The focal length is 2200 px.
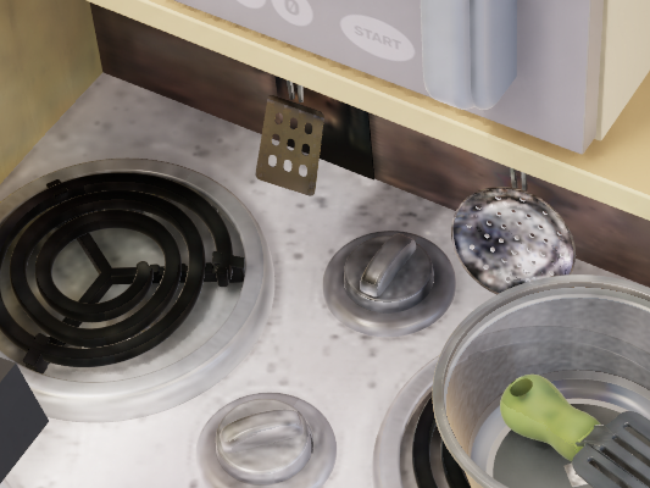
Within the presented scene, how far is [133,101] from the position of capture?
3.243 feet

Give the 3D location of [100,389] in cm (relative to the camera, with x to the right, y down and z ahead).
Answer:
(-8.9, 5.8, 86.7)

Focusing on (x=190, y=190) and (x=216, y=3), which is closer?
(x=216, y=3)

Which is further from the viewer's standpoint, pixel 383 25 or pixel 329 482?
pixel 329 482

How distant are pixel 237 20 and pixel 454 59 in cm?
10.6

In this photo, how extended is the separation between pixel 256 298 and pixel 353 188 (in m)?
0.081

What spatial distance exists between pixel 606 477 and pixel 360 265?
0.170 metres

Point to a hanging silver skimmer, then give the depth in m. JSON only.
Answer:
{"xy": [479, 218], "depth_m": 0.825}

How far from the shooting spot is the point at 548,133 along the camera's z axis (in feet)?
2.037

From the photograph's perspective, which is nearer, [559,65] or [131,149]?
[559,65]

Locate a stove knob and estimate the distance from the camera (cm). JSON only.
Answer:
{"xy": [254, 449], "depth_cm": 84.4}

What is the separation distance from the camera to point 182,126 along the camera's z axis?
97.7cm

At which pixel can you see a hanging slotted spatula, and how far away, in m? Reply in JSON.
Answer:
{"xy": [265, 171], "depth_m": 0.871}

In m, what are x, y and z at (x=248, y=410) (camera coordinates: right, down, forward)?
(-0.030, 0.065, 0.856)

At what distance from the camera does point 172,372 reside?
0.870 meters

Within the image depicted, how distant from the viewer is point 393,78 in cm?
64.1

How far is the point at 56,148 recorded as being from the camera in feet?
3.190

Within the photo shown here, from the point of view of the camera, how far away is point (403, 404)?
2.803 ft

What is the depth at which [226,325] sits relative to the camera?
884mm

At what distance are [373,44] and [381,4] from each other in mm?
17
